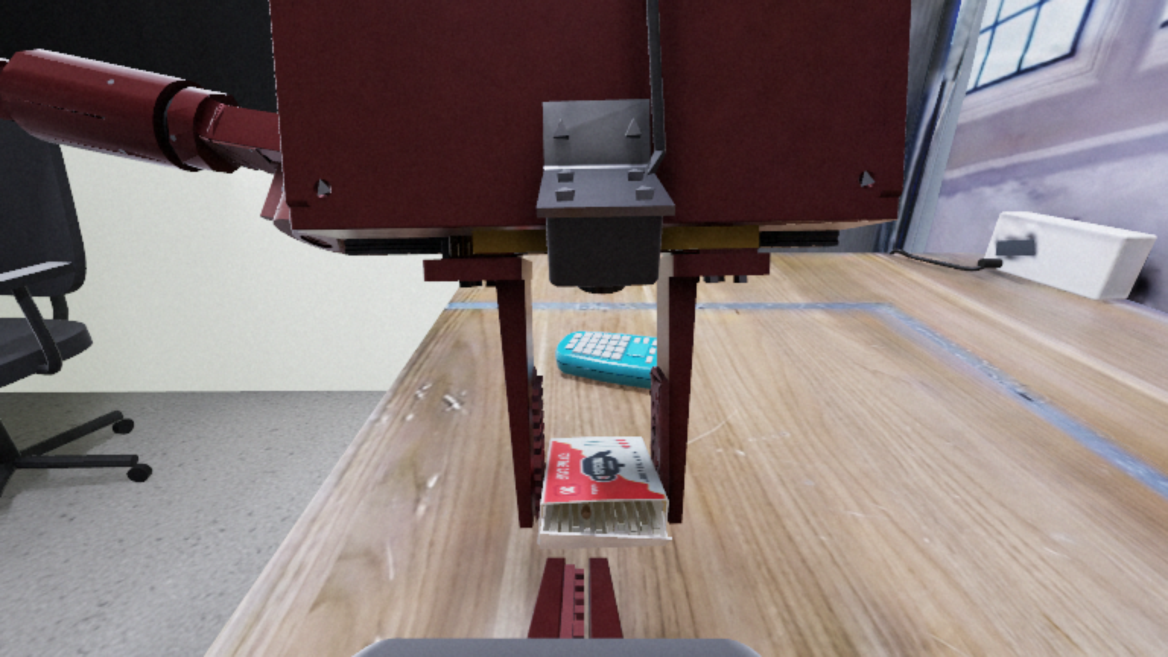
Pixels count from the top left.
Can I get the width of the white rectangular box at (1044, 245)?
8.0 centimetres
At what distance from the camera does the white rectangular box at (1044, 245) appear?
58.3 centimetres
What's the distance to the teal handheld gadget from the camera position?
38.6 centimetres
